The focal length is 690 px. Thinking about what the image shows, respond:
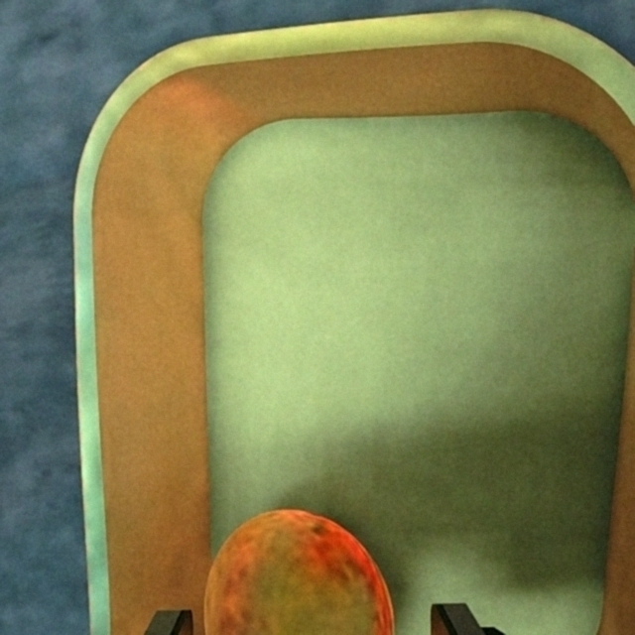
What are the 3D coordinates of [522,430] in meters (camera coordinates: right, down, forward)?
(0.052, 0.028, 0.174)

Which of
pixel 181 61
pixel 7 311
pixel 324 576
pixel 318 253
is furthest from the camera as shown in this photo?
pixel 7 311

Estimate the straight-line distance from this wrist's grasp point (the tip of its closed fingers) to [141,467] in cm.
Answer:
6.1

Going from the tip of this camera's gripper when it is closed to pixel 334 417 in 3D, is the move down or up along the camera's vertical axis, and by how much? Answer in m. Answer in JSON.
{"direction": "up", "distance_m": 0.043}

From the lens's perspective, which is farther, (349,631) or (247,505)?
(247,505)

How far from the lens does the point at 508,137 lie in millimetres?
167

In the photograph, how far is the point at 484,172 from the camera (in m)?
0.169

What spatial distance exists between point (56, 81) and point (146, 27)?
34 mm

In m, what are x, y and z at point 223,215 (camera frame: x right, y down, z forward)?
(-0.026, -0.028, 0.191)

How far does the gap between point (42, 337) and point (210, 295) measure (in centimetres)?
6.3

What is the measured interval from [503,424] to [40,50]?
17.1 cm

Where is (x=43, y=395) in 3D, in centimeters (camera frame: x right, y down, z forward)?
(-8.8, 2.5, 22.2)

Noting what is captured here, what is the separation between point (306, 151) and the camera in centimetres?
18.2

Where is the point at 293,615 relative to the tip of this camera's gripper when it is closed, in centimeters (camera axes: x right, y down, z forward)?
(-0.4, -0.4, 1.2)

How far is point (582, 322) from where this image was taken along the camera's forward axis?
0.167 metres

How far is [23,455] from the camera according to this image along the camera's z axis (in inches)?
8.97

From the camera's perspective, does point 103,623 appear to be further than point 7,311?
No

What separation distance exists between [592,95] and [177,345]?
0.378 feet

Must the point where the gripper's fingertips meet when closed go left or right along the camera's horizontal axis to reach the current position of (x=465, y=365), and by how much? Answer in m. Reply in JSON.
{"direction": "right", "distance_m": 0.039}

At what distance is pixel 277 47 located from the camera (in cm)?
13.0

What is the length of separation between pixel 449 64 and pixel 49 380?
0.158m

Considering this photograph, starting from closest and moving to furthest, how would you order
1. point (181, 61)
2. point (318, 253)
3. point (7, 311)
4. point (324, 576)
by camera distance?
point (181, 61), point (324, 576), point (318, 253), point (7, 311)

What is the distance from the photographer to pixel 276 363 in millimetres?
192

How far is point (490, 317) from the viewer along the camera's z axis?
0.173 metres

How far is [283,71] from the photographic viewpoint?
5.48 inches

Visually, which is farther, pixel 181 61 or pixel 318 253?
pixel 318 253

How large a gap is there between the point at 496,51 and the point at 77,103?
5.21 inches
